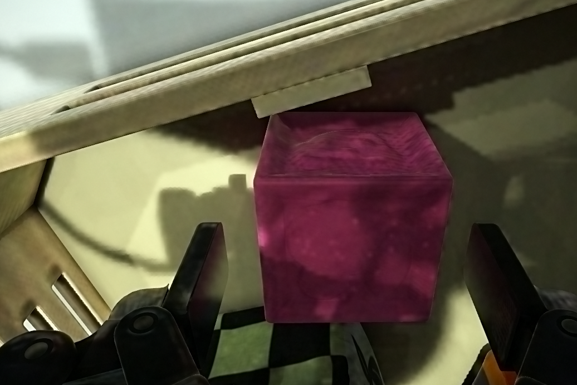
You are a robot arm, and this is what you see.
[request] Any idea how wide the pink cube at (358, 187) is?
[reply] 0.053 metres
